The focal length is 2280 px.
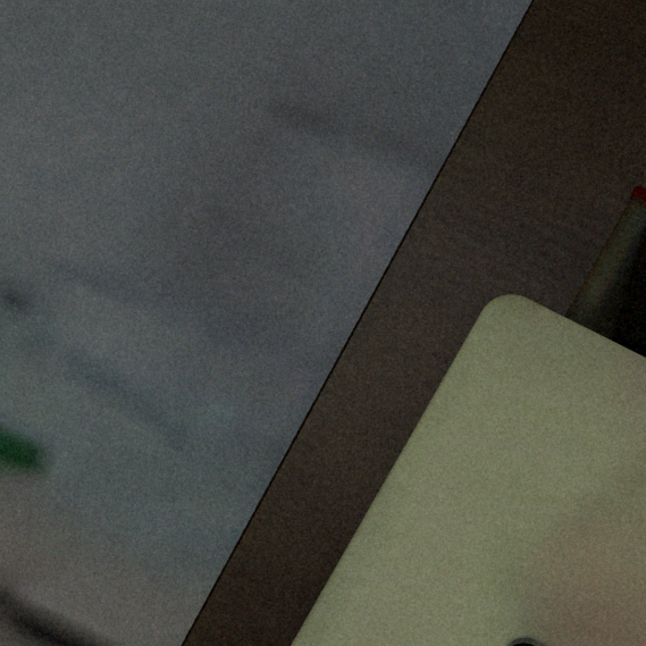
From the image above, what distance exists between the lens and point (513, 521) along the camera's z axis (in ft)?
1.739

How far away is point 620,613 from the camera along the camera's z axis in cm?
52.2

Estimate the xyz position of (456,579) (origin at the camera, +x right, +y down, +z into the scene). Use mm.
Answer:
(31, 59, 526)

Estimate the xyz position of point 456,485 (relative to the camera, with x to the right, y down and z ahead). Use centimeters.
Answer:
(3.1, 3.8, 53.3)

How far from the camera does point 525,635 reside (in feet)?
1.710

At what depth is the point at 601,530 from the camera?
0.529m

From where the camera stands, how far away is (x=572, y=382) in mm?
541

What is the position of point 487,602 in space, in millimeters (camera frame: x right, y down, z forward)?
(38, 64, 524)

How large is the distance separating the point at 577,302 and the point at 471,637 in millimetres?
90

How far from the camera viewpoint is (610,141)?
67.7 centimetres

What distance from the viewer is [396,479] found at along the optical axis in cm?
53.4

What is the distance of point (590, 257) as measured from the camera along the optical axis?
665 millimetres

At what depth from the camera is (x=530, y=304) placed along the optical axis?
548 millimetres

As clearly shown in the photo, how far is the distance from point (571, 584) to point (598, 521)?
0.64 inches
